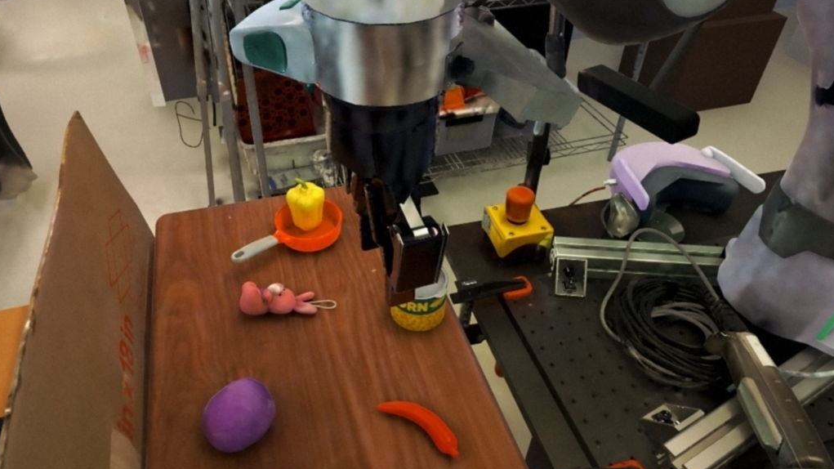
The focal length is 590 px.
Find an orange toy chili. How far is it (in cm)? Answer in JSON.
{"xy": [441, 440], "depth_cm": 56.0}
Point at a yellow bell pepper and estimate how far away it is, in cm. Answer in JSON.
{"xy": [305, 207], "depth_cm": 77.1}
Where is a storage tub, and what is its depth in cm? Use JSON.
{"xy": [460, 140], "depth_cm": 204.3}
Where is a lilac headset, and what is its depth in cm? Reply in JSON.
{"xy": [694, 177], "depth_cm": 88.8}
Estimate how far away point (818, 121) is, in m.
0.566
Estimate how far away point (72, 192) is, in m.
0.644
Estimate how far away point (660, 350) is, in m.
0.660
